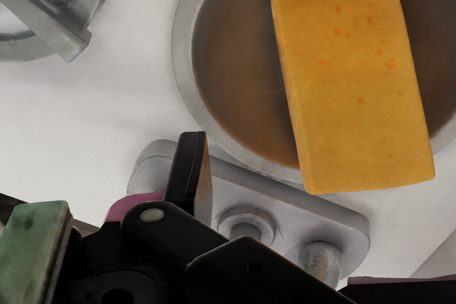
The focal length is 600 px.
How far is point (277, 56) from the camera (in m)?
0.372
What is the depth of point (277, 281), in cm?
8.8
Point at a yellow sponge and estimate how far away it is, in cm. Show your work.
Location: (334, 30)
Edge pixels: (282, 74), (410, 50)
Size in the image = sqrt((410 - 282)^2 + (74 - 50)^2) = 130 px
Real size: about 5.5 cm
Distance from the camera = focal length * real size / size in the image = 600 * 5.5 / 130 = 25.4 cm
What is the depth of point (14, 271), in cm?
9.2
